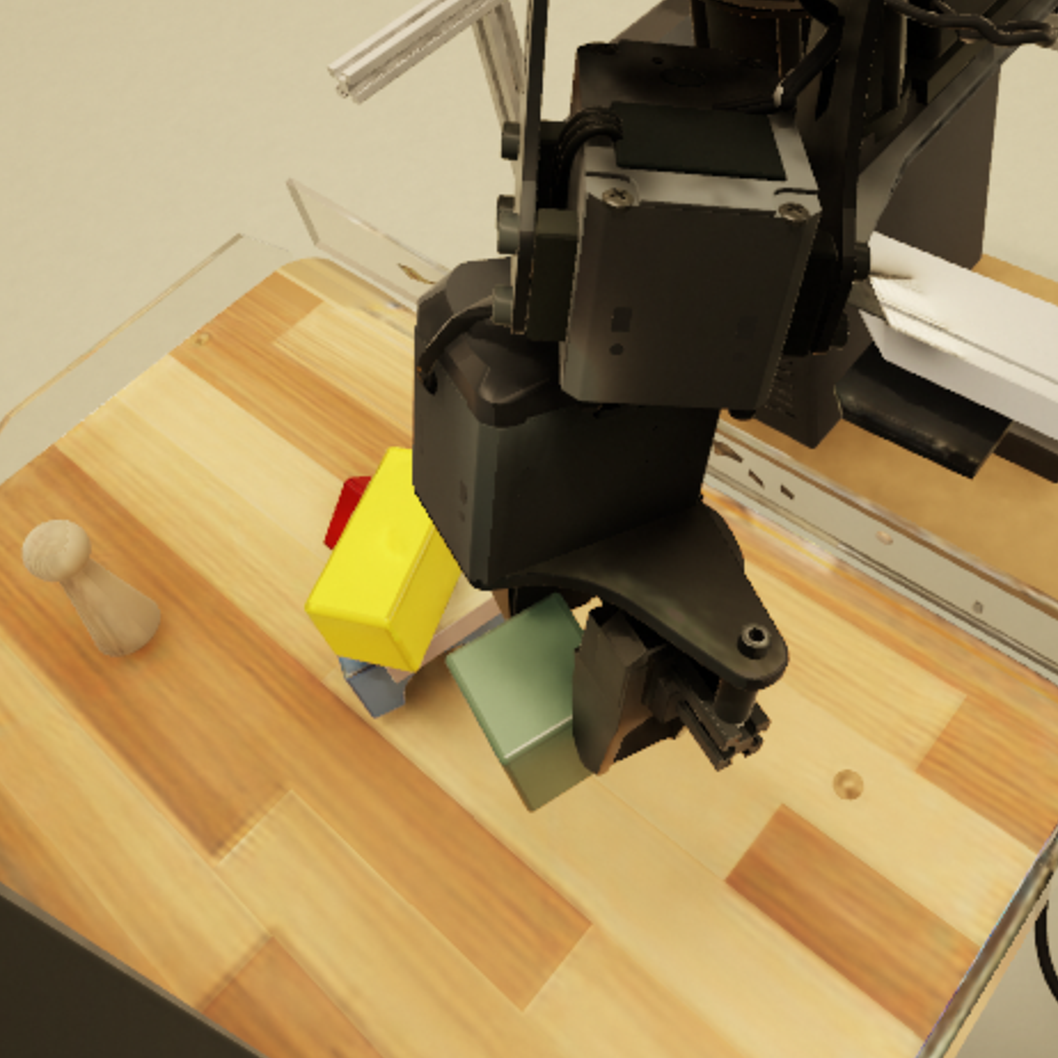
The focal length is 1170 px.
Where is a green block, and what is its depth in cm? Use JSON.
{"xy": [537, 692], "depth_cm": 24.6}
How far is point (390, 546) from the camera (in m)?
0.340
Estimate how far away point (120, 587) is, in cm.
40.2
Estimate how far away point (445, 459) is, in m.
0.189
